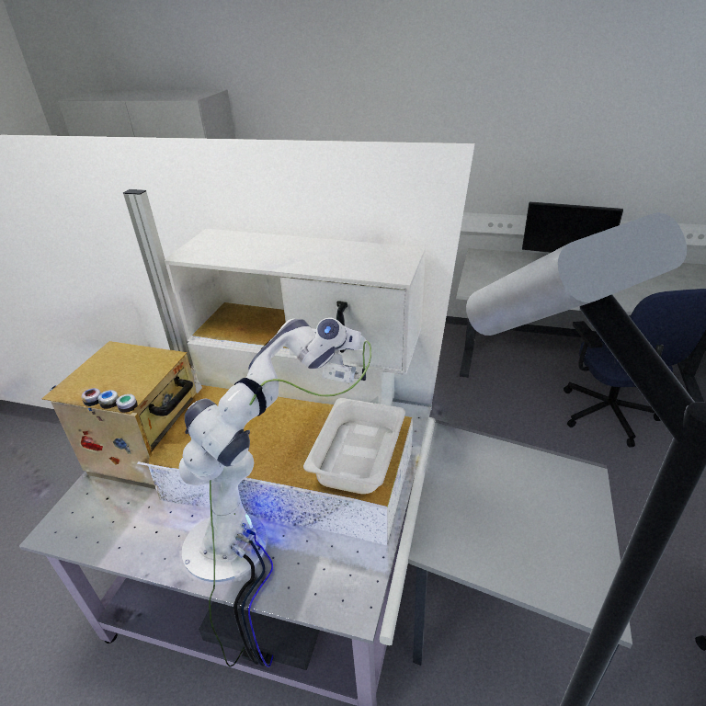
Prompt: depth of the drawer at (160, 415)
Measure in m. Leave out the unit.
Response: 2.05

Prompt: Camera-to-white plastic tub at (346, 458) range, in m? Leave out the unit.
Response: 2.01

Prompt: Estimate the camera's range to point (521, 557). Measure in m. Leave out the unit.
Response: 1.85

Prompt: Estimate the distance from the camera to point (665, 523). Measure in m. Leave out the unit.
Response: 0.35

Prompt: What distance is point (165, 465) from the camera at, in m? Leave out the unit.
Response: 2.02

Prompt: Range to point (435, 438), in m? Leave out the unit.
Response: 2.35

Prompt: From the camera, how far is point (65, 381), in m? Leave out the unit.
Response: 2.13

